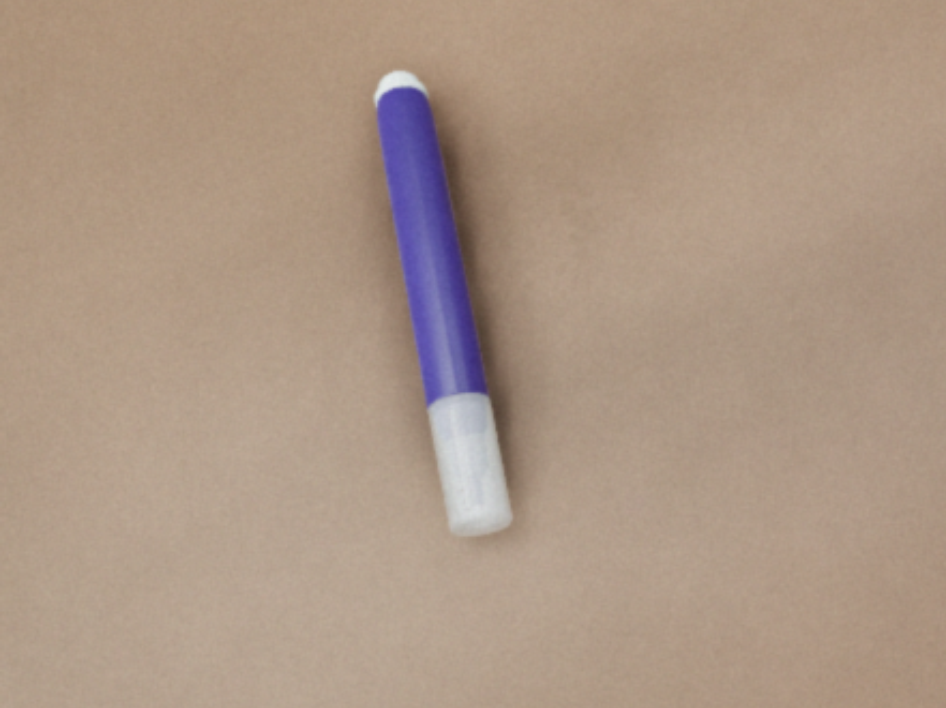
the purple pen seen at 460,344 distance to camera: 27.9 cm
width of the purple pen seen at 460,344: 1.6 cm
